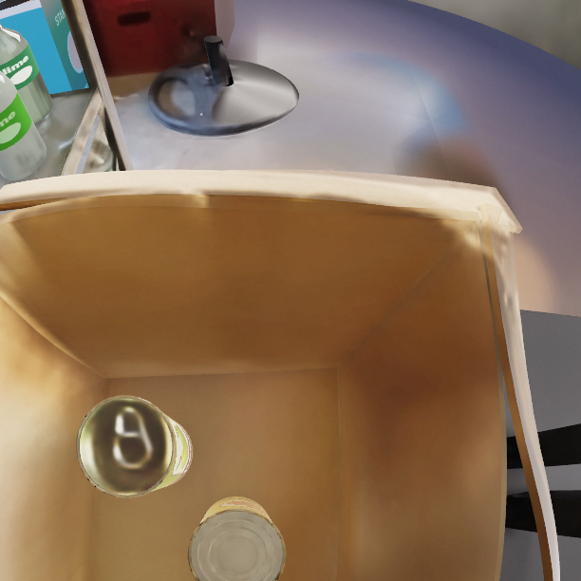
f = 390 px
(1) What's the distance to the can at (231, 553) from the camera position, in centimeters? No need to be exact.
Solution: 18 cm
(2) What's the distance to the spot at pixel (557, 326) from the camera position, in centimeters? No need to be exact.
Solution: 66 cm
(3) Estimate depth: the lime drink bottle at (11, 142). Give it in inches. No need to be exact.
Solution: 14 in
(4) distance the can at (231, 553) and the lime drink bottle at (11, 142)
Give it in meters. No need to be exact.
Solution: 0.48 m
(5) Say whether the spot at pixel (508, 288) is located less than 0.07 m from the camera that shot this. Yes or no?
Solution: no
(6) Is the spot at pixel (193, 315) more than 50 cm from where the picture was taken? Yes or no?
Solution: no
